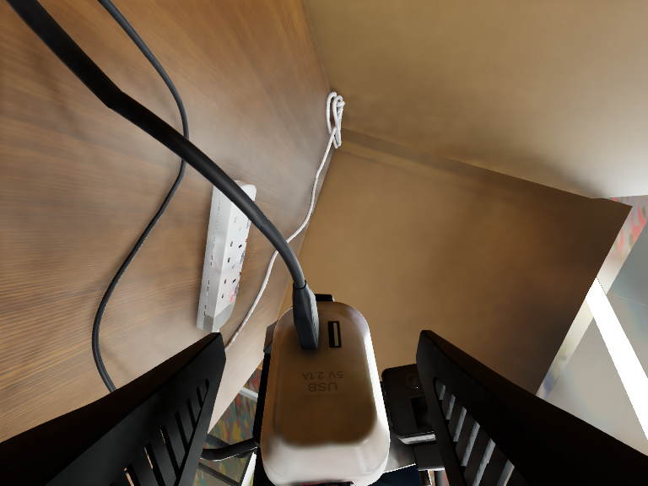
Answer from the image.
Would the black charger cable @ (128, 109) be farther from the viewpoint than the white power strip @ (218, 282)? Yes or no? no
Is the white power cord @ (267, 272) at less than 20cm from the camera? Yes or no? no
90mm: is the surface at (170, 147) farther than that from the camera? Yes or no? no
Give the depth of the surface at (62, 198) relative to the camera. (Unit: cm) around 14.1cm
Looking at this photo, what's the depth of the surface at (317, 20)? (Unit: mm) around 338mm
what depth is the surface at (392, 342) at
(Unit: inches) around 31.2in
